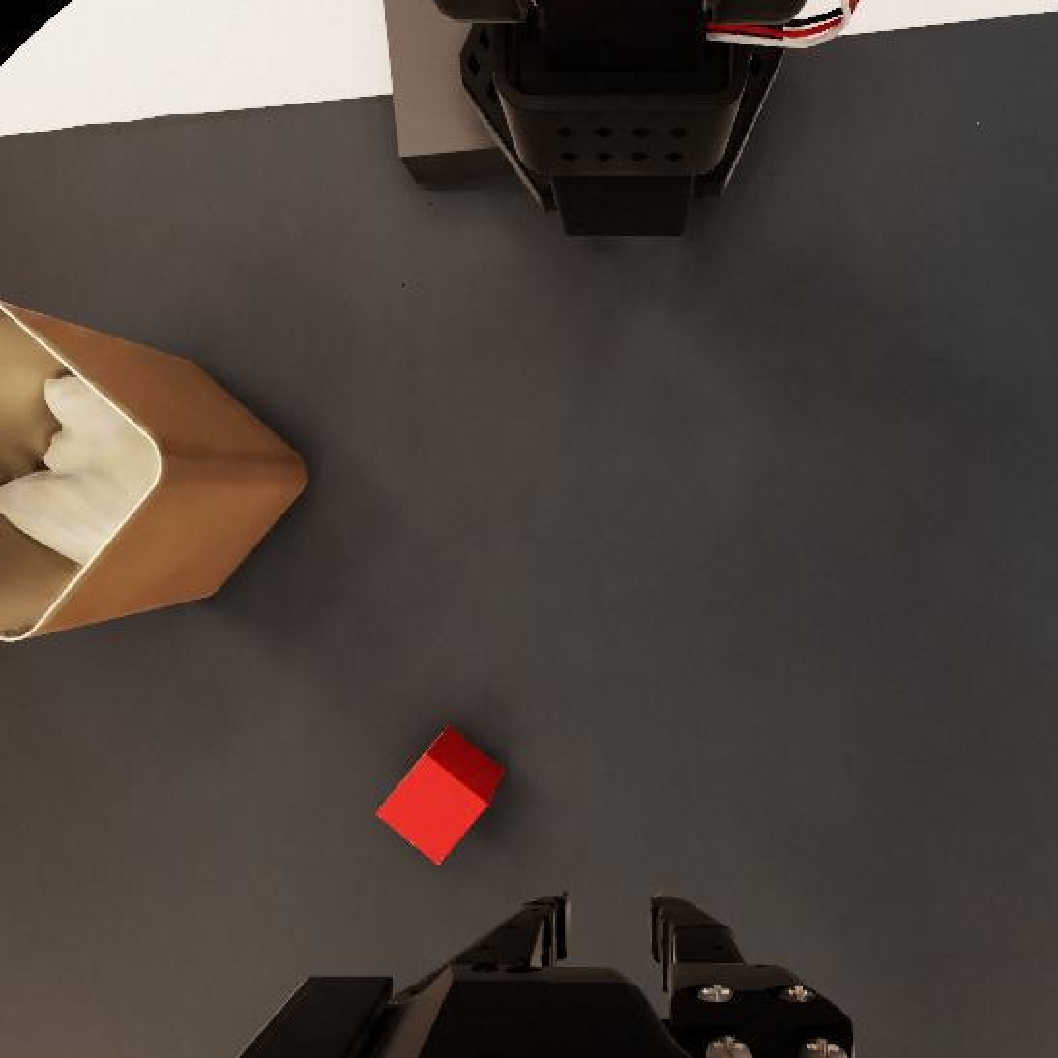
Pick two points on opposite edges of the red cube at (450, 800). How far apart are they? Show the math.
Real size ~ 2.9 cm
Edge pixels: (412, 769), (474, 820)
Size in pixels = sqrt((474 - 412)**2 + (820 - 769)**2) = 80 px
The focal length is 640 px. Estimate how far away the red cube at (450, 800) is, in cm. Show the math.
Distance from the camera = focal length * real size / size in pixels = 640 * 2.9 / 80 = 23.2 cm
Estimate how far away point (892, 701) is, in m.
0.26
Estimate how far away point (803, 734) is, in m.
0.26
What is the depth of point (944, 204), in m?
0.25
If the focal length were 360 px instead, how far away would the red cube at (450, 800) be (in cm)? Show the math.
Distance from the camera = focal length * real size / size in pixels = 360 * 2.9 / 80 = 13.1 cm
